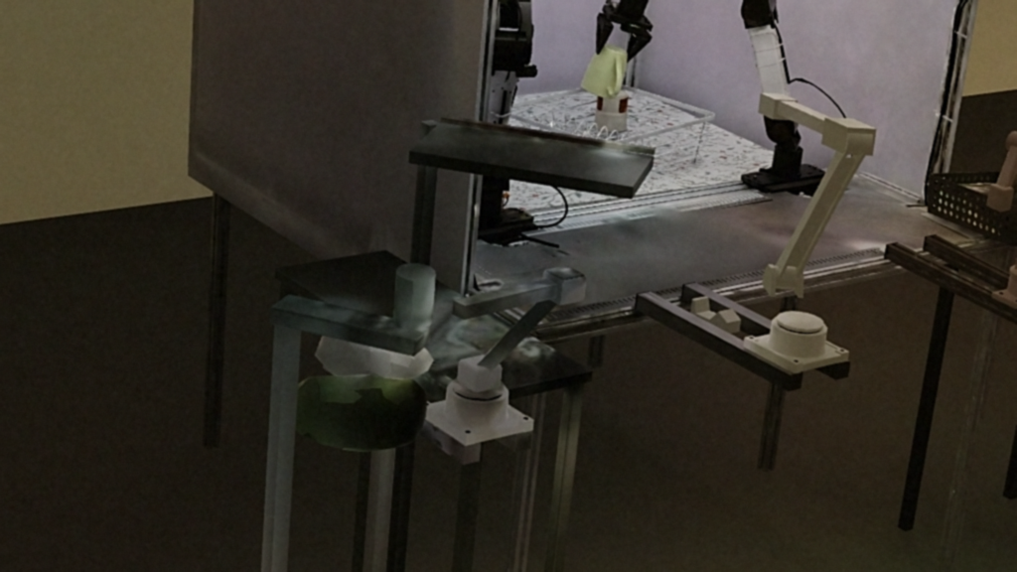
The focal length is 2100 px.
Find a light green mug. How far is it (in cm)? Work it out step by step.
Location: (601, 80)
Edge pixels: (597, 95), (616, 46)
Size in pixels = √((616 - 597)² + (95 - 46)²) = 53 px
Real size ≈ 11.7 cm
Distance from the camera = focal length × real size / size in pixels = 2100 × 11.7 / 53 = 463.6 cm
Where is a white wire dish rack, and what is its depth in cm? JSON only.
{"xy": [637, 136], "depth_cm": 436.1}
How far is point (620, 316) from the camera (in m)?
3.711
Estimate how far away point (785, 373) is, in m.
3.459
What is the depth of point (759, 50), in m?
4.431
